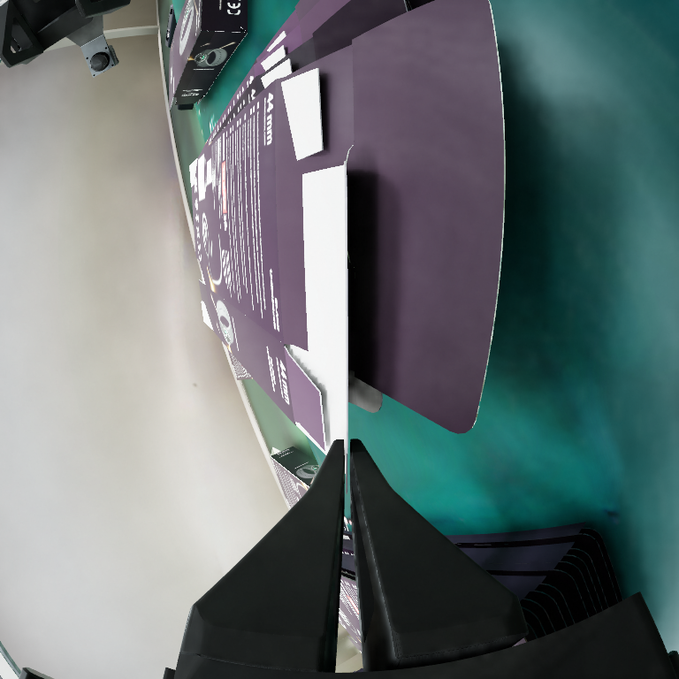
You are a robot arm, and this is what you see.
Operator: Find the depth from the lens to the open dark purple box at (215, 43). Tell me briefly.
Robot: I'd estimate 18.5cm.
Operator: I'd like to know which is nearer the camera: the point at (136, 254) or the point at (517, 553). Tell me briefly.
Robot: The point at (517, 553), I think.
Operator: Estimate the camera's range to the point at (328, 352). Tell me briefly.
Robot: I'd estimate 10.3cm.
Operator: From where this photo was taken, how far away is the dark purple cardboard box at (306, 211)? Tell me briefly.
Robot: Depth: 9.6cm.
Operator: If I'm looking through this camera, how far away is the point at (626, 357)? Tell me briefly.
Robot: Depth: 6.6cm.
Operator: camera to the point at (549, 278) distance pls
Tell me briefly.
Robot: Roughly 8.2cm.
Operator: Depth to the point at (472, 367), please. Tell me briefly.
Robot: I'd estimate 6.4cm.
